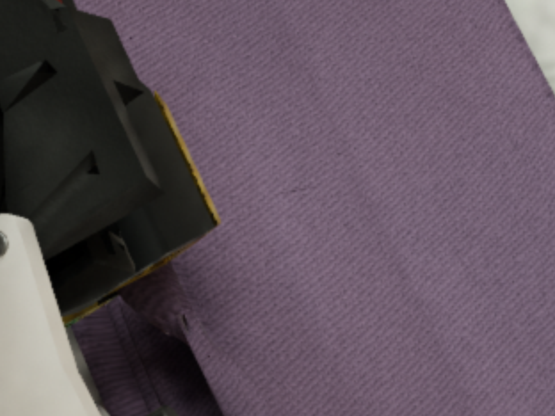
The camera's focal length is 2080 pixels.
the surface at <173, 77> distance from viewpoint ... 20 inches
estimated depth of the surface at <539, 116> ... 21 inches
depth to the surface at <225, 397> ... 19 inches
